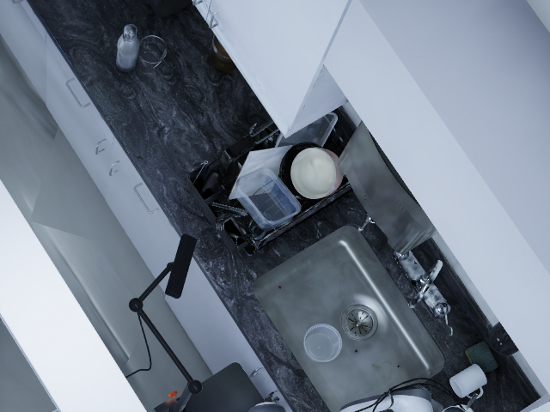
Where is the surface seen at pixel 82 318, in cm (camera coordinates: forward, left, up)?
(300.7, 37.5, -22.1)

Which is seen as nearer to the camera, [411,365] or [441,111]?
[441,111]

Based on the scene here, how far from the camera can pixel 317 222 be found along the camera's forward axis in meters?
4.657

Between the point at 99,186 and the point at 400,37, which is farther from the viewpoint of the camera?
the point at 99,186

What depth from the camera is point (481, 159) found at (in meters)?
3.239

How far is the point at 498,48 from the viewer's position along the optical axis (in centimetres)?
331.9

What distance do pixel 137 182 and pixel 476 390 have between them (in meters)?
1.225

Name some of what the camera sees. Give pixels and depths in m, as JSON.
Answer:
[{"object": "sink drain strainer", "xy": [362, 318], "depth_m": 4.765}, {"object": "clear rectangular container", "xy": [257, 184], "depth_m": 4.553}, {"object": "sponge", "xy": [479, 355], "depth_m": 4.590}, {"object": "bottle", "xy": [126, 44], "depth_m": 4.519}, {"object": "clear plastic tub", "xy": [315, 342], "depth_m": 4.693}, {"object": "cream bowl", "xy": [314, 169], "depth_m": 4.567}]

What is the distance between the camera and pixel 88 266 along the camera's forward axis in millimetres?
5397

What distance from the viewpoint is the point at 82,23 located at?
186.32 inches

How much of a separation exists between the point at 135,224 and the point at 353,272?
82.7cm

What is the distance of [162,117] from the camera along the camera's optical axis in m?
4.683

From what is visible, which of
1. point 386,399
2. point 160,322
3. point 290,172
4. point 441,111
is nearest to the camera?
point 441,111

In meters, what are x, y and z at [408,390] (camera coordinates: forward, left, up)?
(3.925, -0.341, -0.472)

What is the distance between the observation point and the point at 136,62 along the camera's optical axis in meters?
4.691

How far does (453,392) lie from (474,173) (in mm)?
1462

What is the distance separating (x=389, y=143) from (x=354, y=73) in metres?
0.185

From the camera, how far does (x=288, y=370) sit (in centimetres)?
451.3
